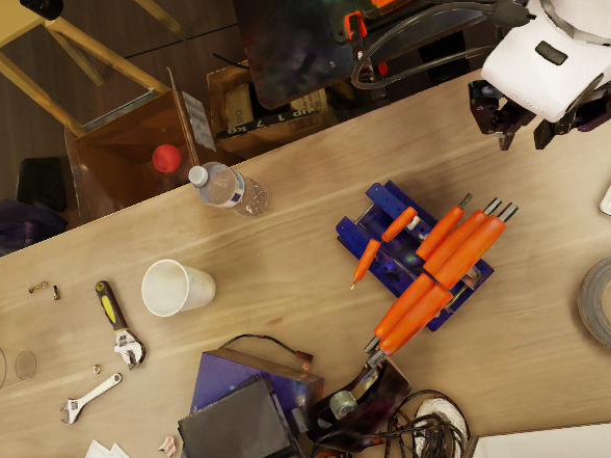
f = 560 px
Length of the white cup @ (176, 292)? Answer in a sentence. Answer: The length of the white cup @ (176, 292) is about 12.2 centimeters.
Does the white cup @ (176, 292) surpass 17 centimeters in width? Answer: No
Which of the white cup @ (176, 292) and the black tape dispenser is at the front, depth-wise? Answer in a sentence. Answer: Comparing how far the white cup @ (176, 292) and the black tape dispenser are from the camera, the nearer is the black tape dispenser.
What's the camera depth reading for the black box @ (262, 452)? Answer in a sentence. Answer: The black box @ (262, 452) lies at roughly 75.8 centimeters from the camera.
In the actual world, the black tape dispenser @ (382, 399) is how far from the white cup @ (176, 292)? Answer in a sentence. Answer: Going straight from the black tape dispenser @ (382, 399) to the white cup @ (176, 292) covers 38.3 centimeters.
